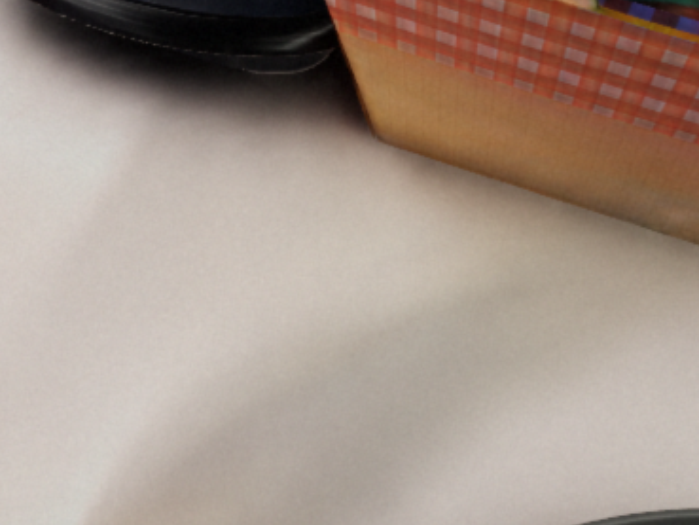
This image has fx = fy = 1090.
**Estimate depth: the surface at (179, 65). (Unit: millimeters) Answer in JSON.**
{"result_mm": 369}

**Estimate depth: the surface at (256, 304). (Unit: millimeters) Answer in JSON.**
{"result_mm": 317}

**Estimate depth: the surface at (211, 258). (Unit: millimeters) Answer in JSON.**
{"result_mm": 325}

**Estimate depth: the surface at (474, 190). (Unit: millimeters) Answer in JSON.**
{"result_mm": 342}

**Estimate depth: the surface at (421, 431). (Unit: millimeters) Answer in JSON.**
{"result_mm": 295}

